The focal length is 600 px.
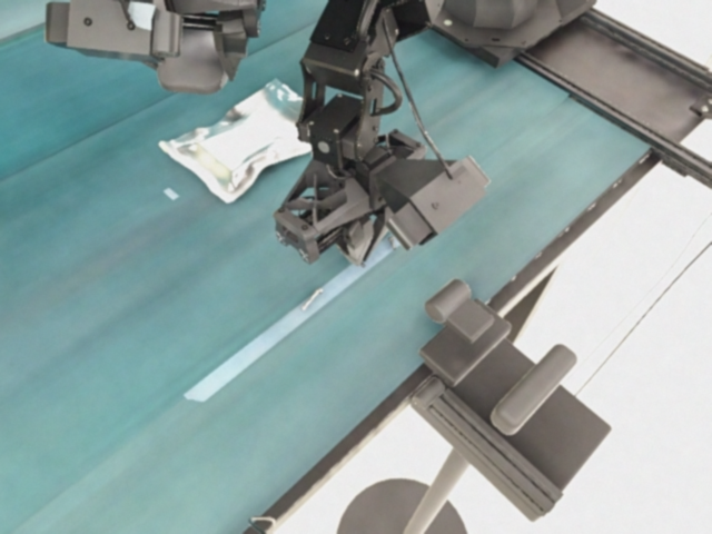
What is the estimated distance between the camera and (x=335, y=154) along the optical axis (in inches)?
17.79

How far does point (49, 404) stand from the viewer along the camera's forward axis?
1.676 ft

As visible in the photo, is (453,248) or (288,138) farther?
(288,138)

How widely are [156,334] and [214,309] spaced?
5.7cm

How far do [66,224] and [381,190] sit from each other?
1.180 ft

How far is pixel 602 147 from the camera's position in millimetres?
743

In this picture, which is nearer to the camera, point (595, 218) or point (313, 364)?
point (313, 364)

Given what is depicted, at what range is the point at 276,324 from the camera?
56.9 centimetres

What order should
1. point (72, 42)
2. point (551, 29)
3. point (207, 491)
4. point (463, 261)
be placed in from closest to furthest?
1. point (72, 42)
2. point (207, 491)
3. point (463, 261)
4. point (551, 29)

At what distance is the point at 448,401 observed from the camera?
1.734 ft

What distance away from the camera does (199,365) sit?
1.772 feet

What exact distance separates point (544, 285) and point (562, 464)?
2.359 feet

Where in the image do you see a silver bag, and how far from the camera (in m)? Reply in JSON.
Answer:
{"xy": [236, 138], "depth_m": 0.682}

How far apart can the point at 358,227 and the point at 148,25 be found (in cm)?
22.1

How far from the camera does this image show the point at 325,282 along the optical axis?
1.972 ft

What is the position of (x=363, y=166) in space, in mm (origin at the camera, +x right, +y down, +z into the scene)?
(6, -79, 467)

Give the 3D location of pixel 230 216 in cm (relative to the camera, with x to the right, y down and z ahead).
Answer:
(-13.5, -5.4, 64.3)

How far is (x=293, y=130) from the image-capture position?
715 millimetres
